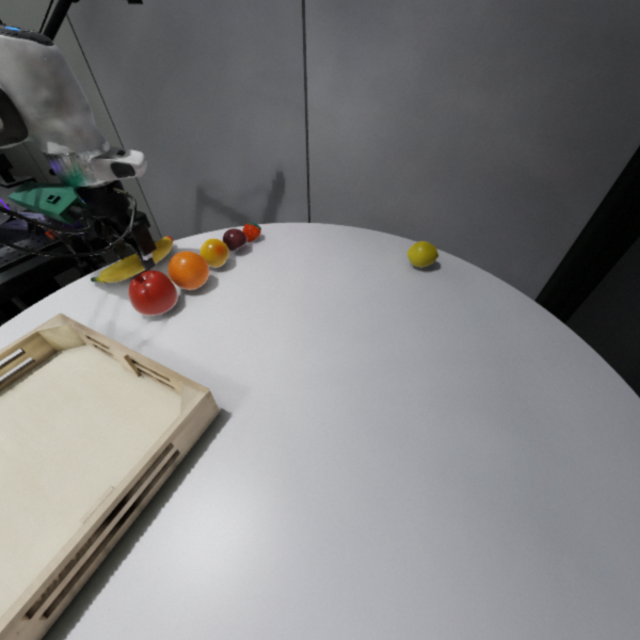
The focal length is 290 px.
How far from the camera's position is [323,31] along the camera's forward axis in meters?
0.874

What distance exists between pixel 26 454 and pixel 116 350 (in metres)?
0.146

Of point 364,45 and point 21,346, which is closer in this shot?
point 21,346

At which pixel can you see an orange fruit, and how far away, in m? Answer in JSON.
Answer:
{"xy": [189, 266], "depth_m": 0.511}

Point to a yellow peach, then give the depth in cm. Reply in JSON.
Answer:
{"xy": [213, 256], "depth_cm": 57.0}

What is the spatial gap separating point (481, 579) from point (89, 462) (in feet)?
1.389

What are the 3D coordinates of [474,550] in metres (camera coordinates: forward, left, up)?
(0.284, -0.147, -0.221)

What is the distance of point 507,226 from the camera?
0.997 m

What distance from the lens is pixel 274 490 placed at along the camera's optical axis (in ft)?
1.043

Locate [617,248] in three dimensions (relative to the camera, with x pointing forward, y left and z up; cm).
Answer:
(90.4, -92.0, 22.4)

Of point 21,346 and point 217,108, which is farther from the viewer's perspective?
point 217,108

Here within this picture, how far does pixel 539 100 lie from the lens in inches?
30.27

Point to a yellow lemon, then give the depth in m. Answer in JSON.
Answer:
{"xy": [417, 253], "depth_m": 0.577}

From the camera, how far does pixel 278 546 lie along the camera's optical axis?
28.4cm

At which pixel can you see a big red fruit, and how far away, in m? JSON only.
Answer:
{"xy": [161, 299], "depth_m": 0.479}

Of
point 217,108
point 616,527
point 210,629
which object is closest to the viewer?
point 210,629

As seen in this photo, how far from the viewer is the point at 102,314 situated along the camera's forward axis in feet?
1.674

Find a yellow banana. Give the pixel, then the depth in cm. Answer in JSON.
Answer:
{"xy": [125, 268], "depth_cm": 56.1}

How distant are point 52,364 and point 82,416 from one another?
125 millimetres

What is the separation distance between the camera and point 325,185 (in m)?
1.201

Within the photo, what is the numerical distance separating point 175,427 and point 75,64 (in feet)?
6.829

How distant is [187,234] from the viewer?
6.114ft
